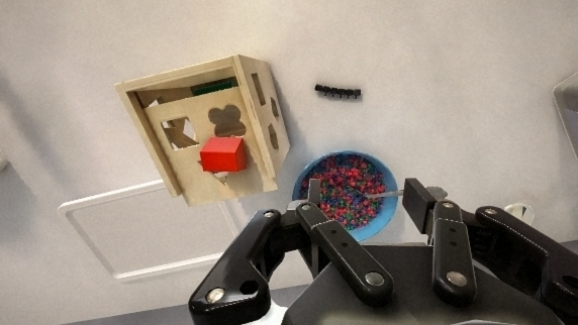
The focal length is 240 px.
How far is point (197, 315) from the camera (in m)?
0.069
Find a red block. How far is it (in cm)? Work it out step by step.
Location: (219, 155)
Edge pixels: (200, 154), (245, 154)
Size in pixels = 245 - 200 = 45 px
Real size: about 4.9 cm
Depth = focal length * real size / size in pixels = 240 * 4.9 / 45 = 26.1 cm
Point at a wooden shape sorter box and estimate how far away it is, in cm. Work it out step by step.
Location: (253, 102)
Edge pixels: (189, 65), (222, 200)
Size in pixels = sqrt((222 - 189)^2 + (200 - 65)^2) = 139 px
Real size: about 16.4 cm
Depth = focal length * real size / size in pixels = 240 * 16.4 / 139 = 28.3 cm
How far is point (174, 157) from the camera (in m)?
0.299
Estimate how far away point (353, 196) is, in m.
0.426
